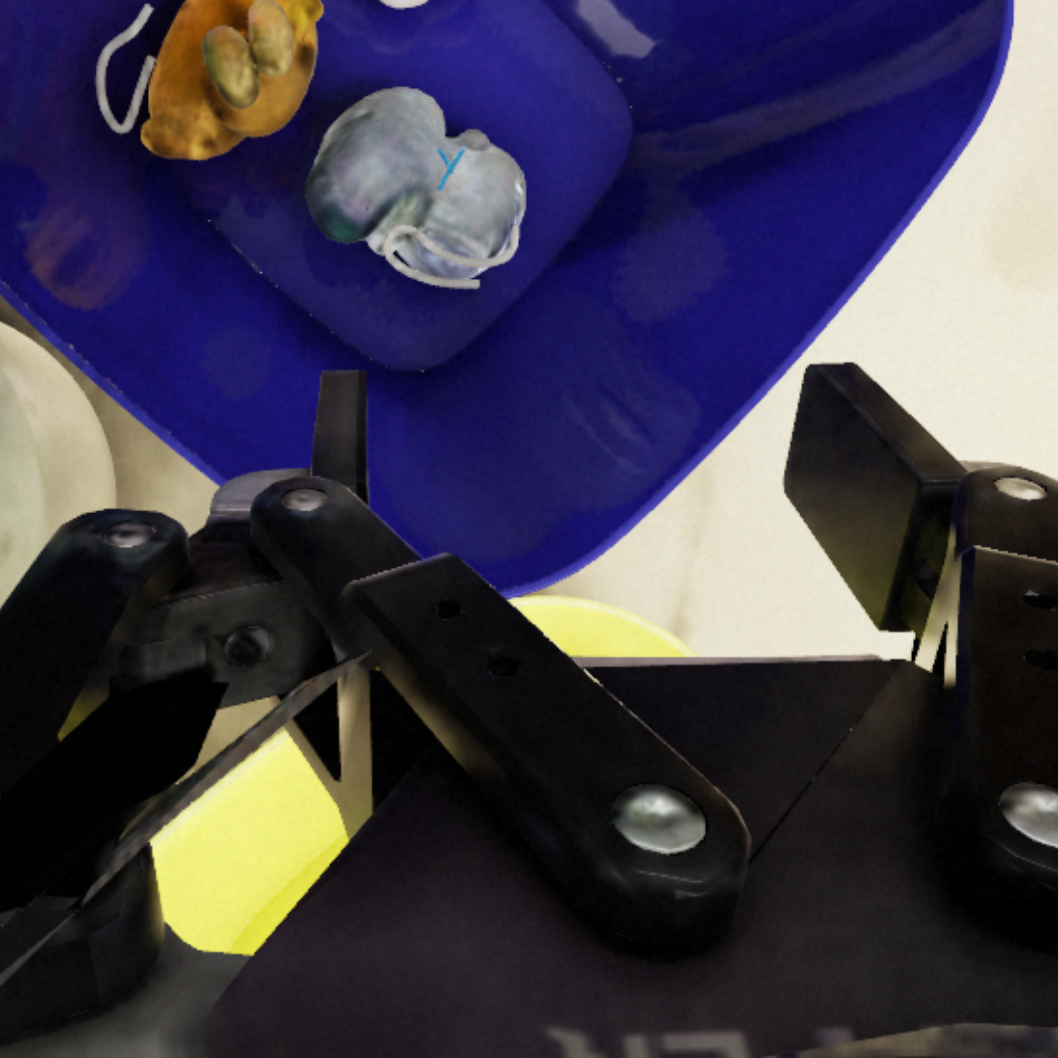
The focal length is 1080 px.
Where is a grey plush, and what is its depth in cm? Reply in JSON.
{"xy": [394, 135], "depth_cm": 24.8}
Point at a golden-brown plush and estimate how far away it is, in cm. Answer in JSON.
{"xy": [211, 66], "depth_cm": 23.2}
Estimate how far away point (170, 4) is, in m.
0.271
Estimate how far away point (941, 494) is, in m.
0.124
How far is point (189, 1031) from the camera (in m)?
0.072
